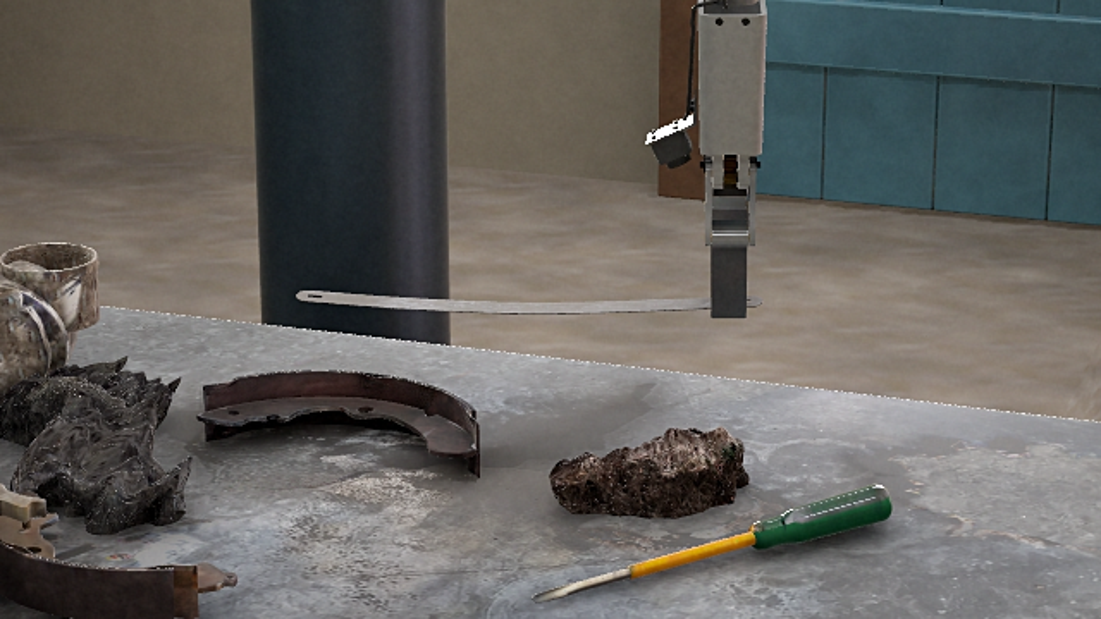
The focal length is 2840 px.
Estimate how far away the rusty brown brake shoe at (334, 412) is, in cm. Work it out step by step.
True span ~ 19.3 cm
Endpoints: (203, 395), (479, 432)
Span in the image = sqrt((479 - 203)**2 + (432 - 395)**2) = 278 px
Distance = focal length * true span / span in the image = 2840 * 19.3 / 278 = 197.2 cm
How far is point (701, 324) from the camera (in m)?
3.773
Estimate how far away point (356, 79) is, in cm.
217.6
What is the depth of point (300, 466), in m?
1.860
